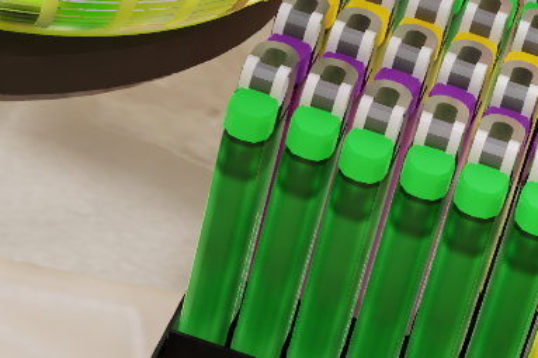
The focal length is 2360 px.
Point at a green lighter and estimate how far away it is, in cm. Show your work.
Pixel: (401, 235)
Opposite edges: (385, 223), (435, 238)
Apparent span = √((435 - 385)² + (238 - 223)²) = 52 px
Real span ≈ 1.1 cm
Distance = focal length · real span / apparent span = 2360 · 1.1 / 52 = 49.9 cm
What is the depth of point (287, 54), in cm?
48.0
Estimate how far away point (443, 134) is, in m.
0.469
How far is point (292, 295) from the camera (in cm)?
49.2
